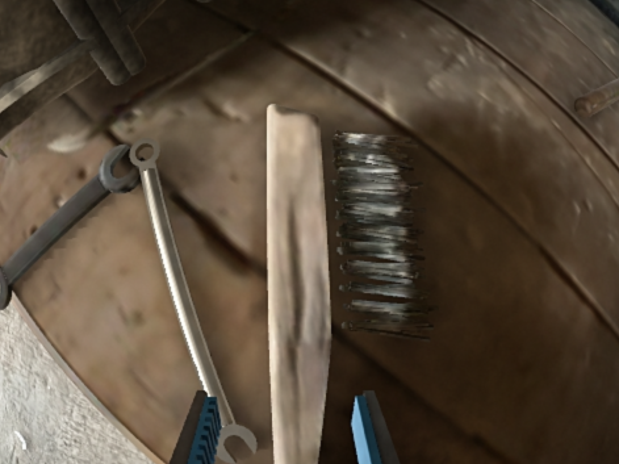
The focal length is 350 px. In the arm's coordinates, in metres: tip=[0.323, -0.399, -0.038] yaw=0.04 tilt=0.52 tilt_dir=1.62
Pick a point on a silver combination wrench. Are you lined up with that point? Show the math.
Silver combination wrench: at (178, 284)
Where the gripper would land: (285, 401)
Offset right in the image ≈ -0.050 m
Offset up in the image ≈ 0.048 m
Image right, in the arm's axes = (cos(yaw), sin(yaw)) = (cos(0.04), sin(0.04)) = (0.999, 0.040)
Image up, in the arm's axes = (-sin(yaw), cos(yaw)) = (-0.040, 0.999)
Move = offset right × image right + offset up × image up = -0.050 × (0.999, 0.040) + 0.048 × (-0.040, 0.999) = (-0.052, 0.046) m
New position = tip + move = (0.323, -0.399) + (-0.052, 0.046) = (0.271, -0.353) m
Distance to move = √((-0.052)² + 0.046²) = 0.069 m
Lined up (within 0.02 m)? 0.069 ≥ 0.02, so no
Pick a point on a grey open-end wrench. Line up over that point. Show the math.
Grey open-end wrench: at (92, 192)
Where the gripper would land: (285, 401)
Offset right in the image ≈ -0.103 m
Offset up in the image ≈ 0.094 m
Image right, in the arm's axes = (cos(yaw), sin(yaw)) = (cos(0.04), sin(0.04)) = (0.999, 0.040)
Image up, in the arm's axes = (-sin(yaw), cos(yaw)) = (-0.040, 0.999)
Move = offset right × image right + offset up × image up = -0.103 × (0.999, 0.040) + 0.094 × (-0.040, 0.999) = (-0.107, 0.090) m
New position = tip + move = (0.323, -0.399) + (-0.107, 0.090) = (0.216, -0.309) m
Distance to move = √((-0.107)² + 0.090²) = 0.140 m
Lined up before moving (within 0.02 m)? 0.140 ≥ 0.02, so no
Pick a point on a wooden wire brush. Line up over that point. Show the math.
Wooden wire brush: at (302, 228)
Where the gripper would land: (285, 401)
Offset right in the image ≈ 0.007 m
Offset up in the image ≈ 0.071 m
Image right, in the arm's axes = (cos(yaw), sin(yaw)) = (cos(0.04), sin(0.04)) = (0.999, 0.040)
Image up, in the arm's axes = (-sin(yaw), cos(yaw)) = (-0.040, 0.999)
Move = offset right × image right + offset up × image up = 0.007 × (0.999, 0.040) + 0.071 × (-0.040, 0.999) = (0.004, 0.071) m
New position = tip + move = (0.323, -0.399) + (0.004, 0.071) = (0.327, -0.328) m
Distance to move = √(0.004² + 0.071²) = 0.071 m
Lined up before moving (within 0.02 m)? 0.071 ≥ 0.02, so no
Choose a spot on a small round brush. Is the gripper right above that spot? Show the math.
Small round brush: at (582, 104)
Where the gripper would land: (285, 401)
Offset right in the image ≈ 0.208 m
Offset up in the image ≈ 0.164 m
Image right, in the arm's axes = (cos(yaw), sin(yaw)) = (cos(0.04), sin(0.04)) = (0.999, 0.040)
Image up, in the arm's axes = (-sin(yaw), cos(yaw)) = (-0.040, 0.999)
Move = offset right × image right + offset up × image up = 0.208 × (0.999, 0.040) + 0.164 × (-0.040, 0.999) = (0.201, 0.172) m
New position = tip + move = (0.323, -0.399) + (0.201, 0.172) = (0.524, -0.227) m
Distance to move = √(0.201² + 0.172²) = 0.265 m
Lined up (within 0.02 m)? 0.265 ≥ 0.02, so no
